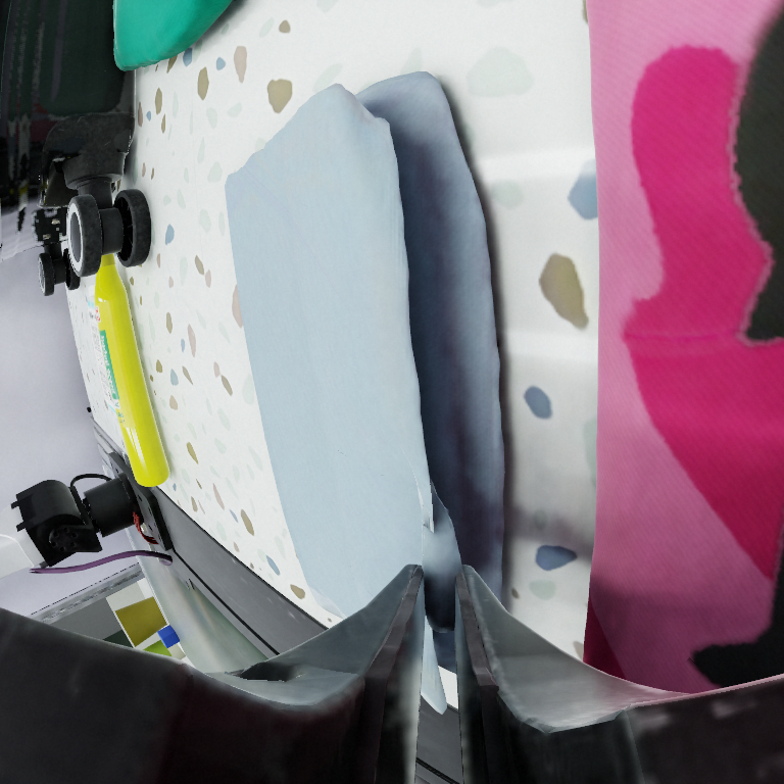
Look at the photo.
<question>Moving forward 27 cm along where it's aimed, does the hand stay short of the yellow bottle at pixel column 117, row 349?</question>
<answer>no</answer>
<question>What's the sideways correction so the jaws line up with the yellow bottle at pixel column 117, row 349? Tell me briefly.</question>
<answer>Probably 26.2 cm to the left.</answer>
